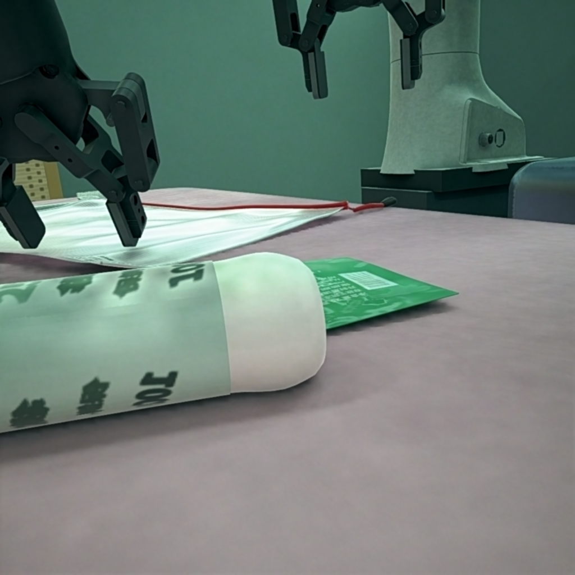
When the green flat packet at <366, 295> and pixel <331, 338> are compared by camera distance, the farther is the green flat packet at <366, 295>.
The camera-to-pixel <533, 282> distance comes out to 0.225 m.
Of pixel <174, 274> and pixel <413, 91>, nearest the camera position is pixel <174, 274>.
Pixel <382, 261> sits 0.284 m from the camera.
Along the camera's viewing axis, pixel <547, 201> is 0.531 m out.
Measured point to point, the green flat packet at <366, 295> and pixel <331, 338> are 0.036 m apart.
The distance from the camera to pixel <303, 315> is 0.130 m.
